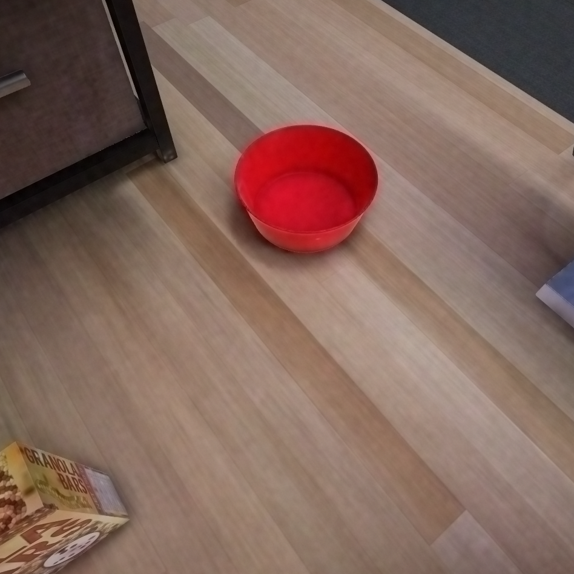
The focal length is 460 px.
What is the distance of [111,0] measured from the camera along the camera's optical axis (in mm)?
321

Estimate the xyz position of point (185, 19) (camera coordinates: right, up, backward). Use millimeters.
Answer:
(-124, 329, -573)

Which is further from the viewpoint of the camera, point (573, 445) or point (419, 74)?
point (419, 74)

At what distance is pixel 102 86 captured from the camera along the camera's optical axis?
36.5 cm

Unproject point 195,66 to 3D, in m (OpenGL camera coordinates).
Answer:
(-0.104, 0.250, -0.527)

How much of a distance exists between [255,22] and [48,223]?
35.0 centimetres

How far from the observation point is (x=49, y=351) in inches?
14.08

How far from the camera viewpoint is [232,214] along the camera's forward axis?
421 mm

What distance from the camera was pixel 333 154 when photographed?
0.42 meters

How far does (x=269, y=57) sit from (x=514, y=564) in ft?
1.73

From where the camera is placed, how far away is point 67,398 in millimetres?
339

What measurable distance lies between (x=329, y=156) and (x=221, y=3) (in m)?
0.31

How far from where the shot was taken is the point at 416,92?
50.0cm

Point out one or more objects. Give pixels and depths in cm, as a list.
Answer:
- red bowl [300, 164]: 43.7 cm

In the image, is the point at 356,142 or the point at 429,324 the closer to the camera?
the point at 429,324

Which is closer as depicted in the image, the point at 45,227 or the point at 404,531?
the point at 404,531

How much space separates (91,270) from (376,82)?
0.36m

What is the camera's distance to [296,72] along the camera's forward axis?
1.704 feet
